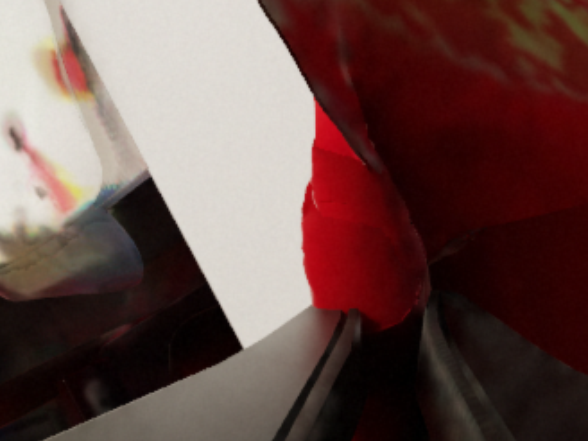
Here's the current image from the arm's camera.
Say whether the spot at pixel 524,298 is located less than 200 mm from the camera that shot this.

Yes

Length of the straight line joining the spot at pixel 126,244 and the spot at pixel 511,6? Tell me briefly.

537 mm

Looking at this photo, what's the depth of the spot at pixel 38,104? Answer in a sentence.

I'd estimate 585 mm.

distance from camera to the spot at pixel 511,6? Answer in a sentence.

I'd estimate 139 mm.

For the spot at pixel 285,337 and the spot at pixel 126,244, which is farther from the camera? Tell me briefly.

Looks like the spot at pixel 126,244.

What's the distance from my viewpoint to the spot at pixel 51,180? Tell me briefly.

607 mm, roughly.

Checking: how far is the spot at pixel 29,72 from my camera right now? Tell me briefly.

About 586 mm.

